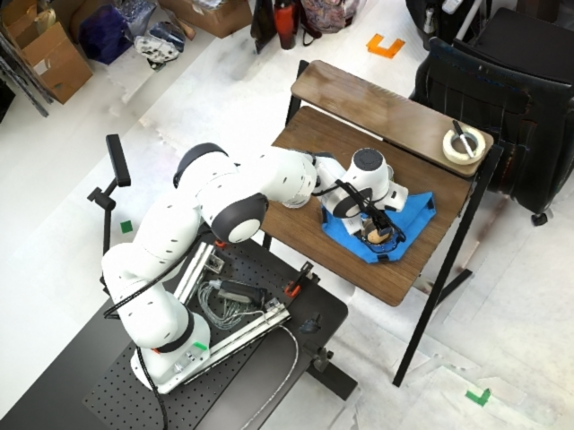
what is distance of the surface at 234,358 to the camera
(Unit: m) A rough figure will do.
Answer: Approximately 1.8 m
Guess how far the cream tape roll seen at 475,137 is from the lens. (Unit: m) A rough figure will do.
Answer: Approximately 1.8 m
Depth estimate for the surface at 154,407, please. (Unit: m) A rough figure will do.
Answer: Approximately 1.7 m
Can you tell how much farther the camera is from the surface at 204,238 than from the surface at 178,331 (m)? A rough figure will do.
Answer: Approximately 0.4 m
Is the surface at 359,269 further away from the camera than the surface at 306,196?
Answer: Yes
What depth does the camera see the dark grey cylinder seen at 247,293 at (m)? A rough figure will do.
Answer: Approximately 1.8 m
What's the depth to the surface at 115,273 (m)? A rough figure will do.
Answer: Approximately 1.4 m
